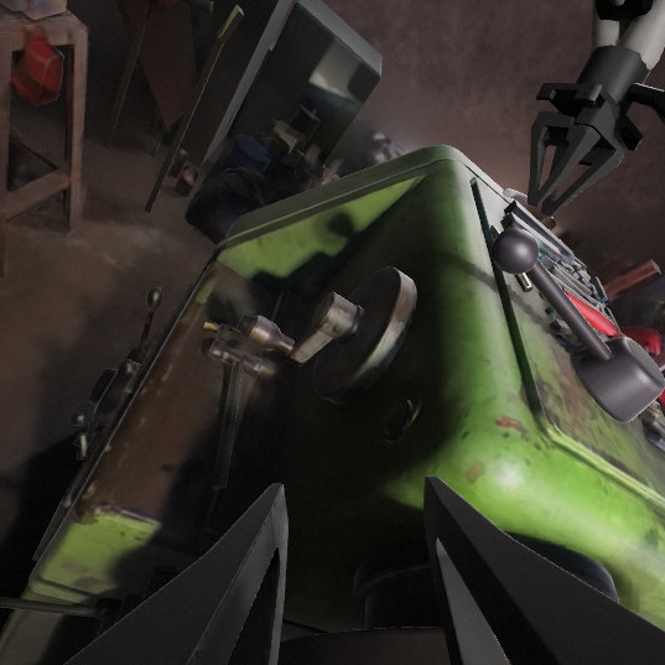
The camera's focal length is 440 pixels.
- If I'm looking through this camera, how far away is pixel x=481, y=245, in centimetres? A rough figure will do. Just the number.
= 50
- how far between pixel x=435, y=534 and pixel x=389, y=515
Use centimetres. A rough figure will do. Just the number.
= 27
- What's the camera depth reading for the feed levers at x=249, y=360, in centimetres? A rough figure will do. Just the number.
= 66
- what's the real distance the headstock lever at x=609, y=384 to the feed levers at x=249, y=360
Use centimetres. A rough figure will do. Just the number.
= 47
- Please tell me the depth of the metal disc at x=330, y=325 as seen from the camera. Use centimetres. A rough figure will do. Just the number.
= 49
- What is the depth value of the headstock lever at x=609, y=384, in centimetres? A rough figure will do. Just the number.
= 38
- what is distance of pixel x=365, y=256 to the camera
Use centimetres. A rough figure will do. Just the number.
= 71
